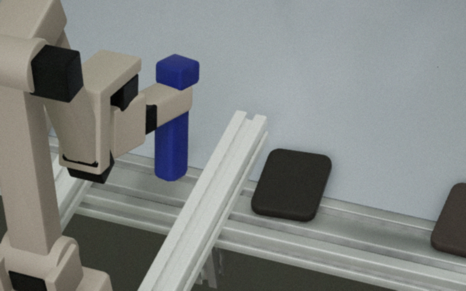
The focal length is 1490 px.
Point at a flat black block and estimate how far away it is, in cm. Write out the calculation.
Pixel: (286, 196)
Opposite edges: (260, 174), (322, 195)
Size in pixels = sqrt((322 - 260)^2 + (195 - 174)^2) = 65 px
True size: about 5.9 cm
Distance = focal length * true size / size in pixels = 1490 * 5.9 / 65 = 135.2 cm
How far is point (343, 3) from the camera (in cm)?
148.2
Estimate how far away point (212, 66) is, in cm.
143.2
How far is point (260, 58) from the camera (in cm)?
143.4
